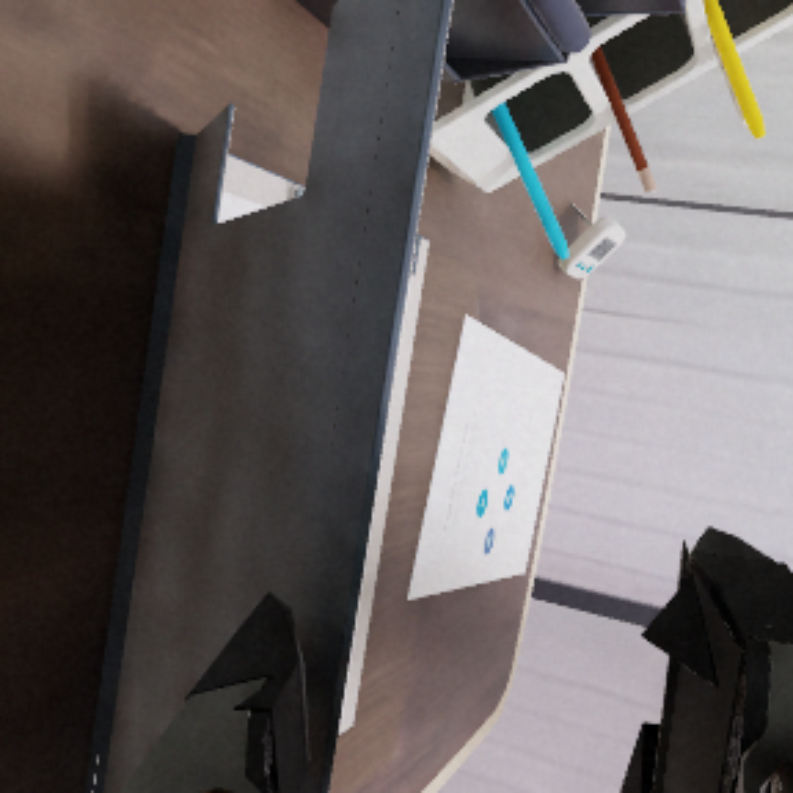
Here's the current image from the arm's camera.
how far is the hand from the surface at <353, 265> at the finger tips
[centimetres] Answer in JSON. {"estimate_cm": 6.5}
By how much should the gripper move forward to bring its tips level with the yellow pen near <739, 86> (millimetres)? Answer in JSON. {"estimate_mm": 377}
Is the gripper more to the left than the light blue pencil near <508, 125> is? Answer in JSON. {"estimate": true}
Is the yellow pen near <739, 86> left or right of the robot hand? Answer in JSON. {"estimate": "right"}
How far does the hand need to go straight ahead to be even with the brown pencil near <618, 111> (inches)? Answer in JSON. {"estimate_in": 16.6}
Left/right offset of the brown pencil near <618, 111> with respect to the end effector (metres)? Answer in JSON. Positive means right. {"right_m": 0.095}
